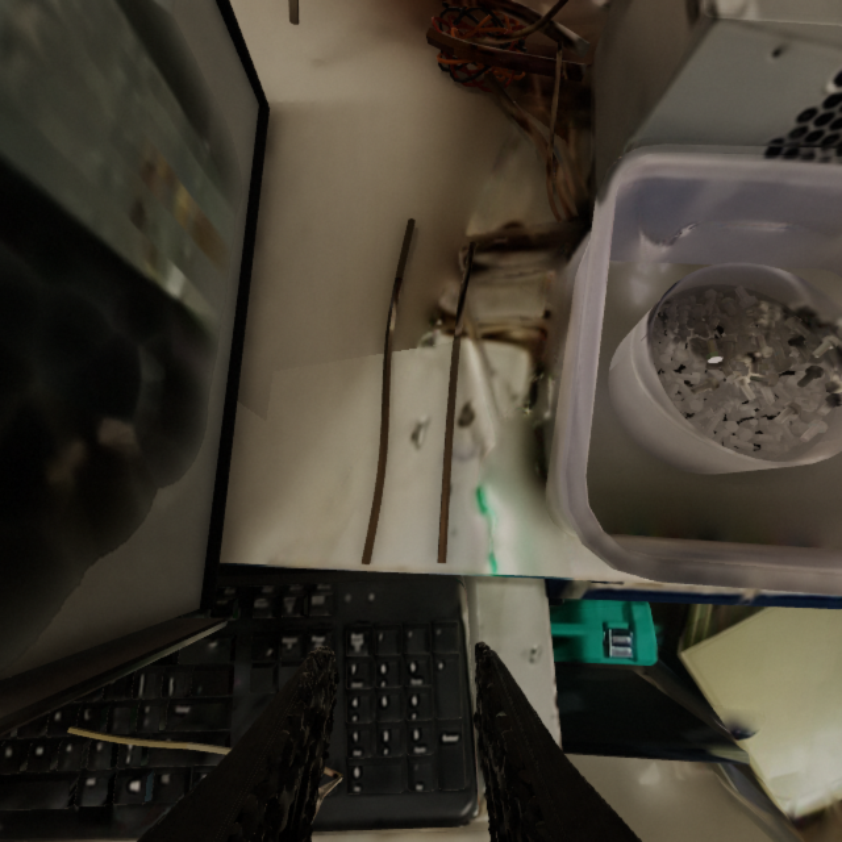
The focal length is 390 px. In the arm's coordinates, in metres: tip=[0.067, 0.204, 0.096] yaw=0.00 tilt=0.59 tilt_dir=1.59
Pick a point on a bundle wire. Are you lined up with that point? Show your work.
Bundle wire: pixel (538, 140)
Going straight down, the gripper lands at: (419, 574)
Offset right in the image ≈ 0.079 m
Offset up in the image ≈ 0.271 m
Image right, in the arm's axes = (cos(yaw), sin(yaw)) = (cos(0.00), sin(0.00)) = (1.000, 0.000)
Image up, in the arm's axes = (-sin(yaw), cos(yaw)) = (0.000, 1.000)
Move = offset right * image right + offset up * image up = 0.079 * (1.000, 0.000) + 0.271 * (0.000, 1.000) = (0.079, 0.271) m
Goal = tip + move = (0.067, 0.204) + (0.079, 0.271) = (0.146, 0.475) m
Length of the move = sqrt(0.079^2 + 0.271^2) = 0.282 m
Lined up (within 0.02 m)? 0.282 >= 0.02, so no
